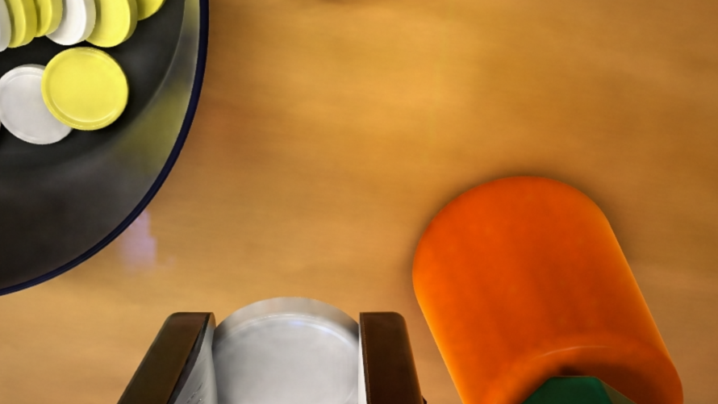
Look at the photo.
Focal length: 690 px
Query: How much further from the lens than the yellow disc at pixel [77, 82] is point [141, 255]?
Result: 1.6 inches
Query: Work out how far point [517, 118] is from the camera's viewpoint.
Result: 9.4 inches
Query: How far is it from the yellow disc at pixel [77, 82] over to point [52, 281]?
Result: 3.4 inches
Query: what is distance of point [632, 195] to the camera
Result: 10.0 inches
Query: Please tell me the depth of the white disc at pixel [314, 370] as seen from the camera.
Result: 4.1 inches
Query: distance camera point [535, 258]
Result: 8.2 inches
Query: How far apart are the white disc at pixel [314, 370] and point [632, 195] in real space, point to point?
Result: 7.3 inches
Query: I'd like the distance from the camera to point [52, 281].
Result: 10.3 inches
